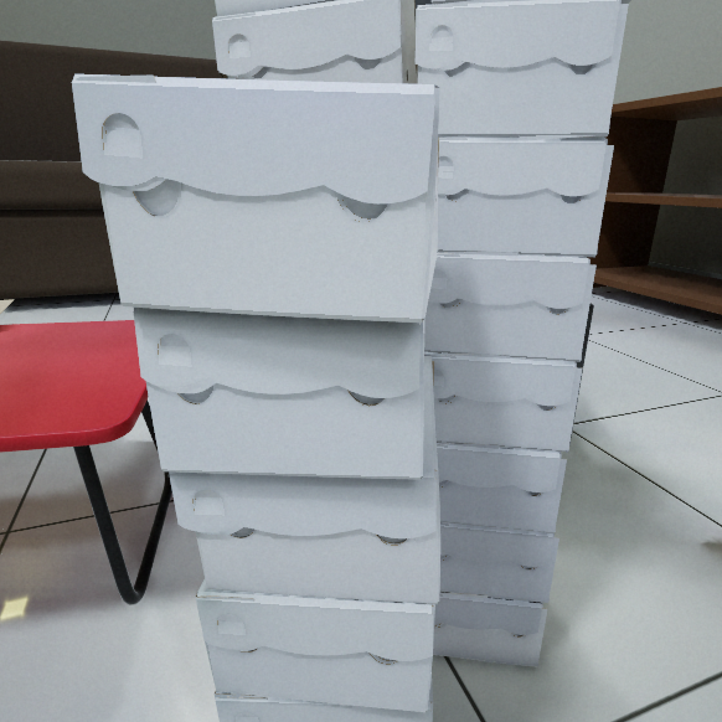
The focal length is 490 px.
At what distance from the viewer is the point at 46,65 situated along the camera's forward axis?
174.2cm

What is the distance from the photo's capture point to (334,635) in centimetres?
23.4

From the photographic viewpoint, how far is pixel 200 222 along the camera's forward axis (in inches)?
6.33

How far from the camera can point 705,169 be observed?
5.677 feet

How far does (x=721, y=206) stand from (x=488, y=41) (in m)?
1.401

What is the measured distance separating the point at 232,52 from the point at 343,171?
0.700 feet

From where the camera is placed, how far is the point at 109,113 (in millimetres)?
152

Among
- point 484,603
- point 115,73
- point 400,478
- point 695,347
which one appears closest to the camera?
point 400,478

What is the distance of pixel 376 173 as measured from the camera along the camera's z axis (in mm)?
145

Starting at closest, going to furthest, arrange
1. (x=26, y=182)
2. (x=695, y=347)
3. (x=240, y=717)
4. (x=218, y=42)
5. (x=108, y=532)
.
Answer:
(x=240, y=717)
(x=218, y=42)
(x=108, y=532)
(x=695, y=347)
(x=26, y=182)

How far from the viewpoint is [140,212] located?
0.163 m

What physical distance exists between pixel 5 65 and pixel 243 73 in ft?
6.663

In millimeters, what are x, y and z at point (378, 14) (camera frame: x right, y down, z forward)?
(10, -199, 275)

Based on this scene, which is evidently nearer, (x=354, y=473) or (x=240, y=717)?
(x=354, y=473)

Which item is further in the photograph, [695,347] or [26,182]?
[26,182]

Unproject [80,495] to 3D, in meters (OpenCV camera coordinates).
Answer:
(-0.364, 0.174, 0.642)

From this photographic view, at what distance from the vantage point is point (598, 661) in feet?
1.421

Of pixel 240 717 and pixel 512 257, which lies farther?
pixel 512 257

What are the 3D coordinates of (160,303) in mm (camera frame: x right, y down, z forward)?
(-71, -21, 174)

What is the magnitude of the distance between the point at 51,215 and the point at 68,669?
1.361m

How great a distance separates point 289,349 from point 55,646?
1.434 feet

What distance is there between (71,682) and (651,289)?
1692 millimetres

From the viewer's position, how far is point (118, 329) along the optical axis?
0.589 metres
